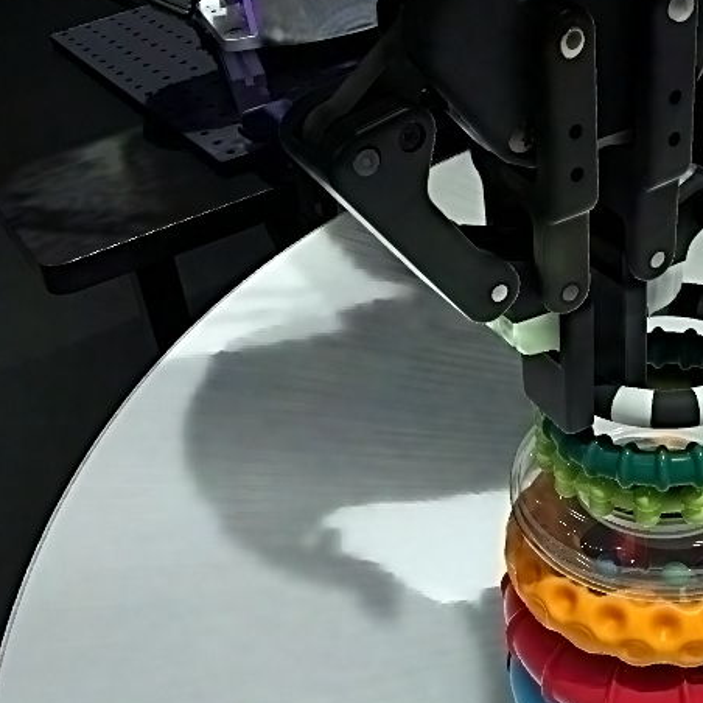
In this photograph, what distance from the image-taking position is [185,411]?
0.555m

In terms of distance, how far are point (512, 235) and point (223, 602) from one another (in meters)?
0.226

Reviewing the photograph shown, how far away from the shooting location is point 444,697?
39.0 cm

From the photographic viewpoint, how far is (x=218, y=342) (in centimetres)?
60.3

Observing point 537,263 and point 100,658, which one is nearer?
point 537,263

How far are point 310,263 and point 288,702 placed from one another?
31.3 cm

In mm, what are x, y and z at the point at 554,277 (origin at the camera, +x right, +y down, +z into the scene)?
(45, -16, 263)

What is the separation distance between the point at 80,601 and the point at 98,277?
1.164ft

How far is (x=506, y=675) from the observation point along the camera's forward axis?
39.4 cm

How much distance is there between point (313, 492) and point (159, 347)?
4.965ft

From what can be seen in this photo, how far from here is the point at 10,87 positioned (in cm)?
110.2

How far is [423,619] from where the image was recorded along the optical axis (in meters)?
0.421

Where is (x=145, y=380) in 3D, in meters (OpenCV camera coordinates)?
(-0.103, 0.014, 0.583)

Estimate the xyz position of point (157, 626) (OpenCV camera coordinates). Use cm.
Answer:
(-7.4, 10.4, 43.6)

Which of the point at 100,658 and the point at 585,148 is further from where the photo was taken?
the point at 100,658

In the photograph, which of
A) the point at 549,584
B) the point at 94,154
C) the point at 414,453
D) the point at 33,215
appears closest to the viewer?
the point at 549,584

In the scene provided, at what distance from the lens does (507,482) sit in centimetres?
47.9

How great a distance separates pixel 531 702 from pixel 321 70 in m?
0.690

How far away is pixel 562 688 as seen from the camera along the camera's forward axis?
0.331m

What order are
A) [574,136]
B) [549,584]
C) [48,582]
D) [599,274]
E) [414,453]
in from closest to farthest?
[574,136]
[599,274]
[549,584]
[48,582]
[414,453]

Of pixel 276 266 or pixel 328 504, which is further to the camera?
pixel 276 266

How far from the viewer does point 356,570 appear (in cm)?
44.8

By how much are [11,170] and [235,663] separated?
0.605 meters
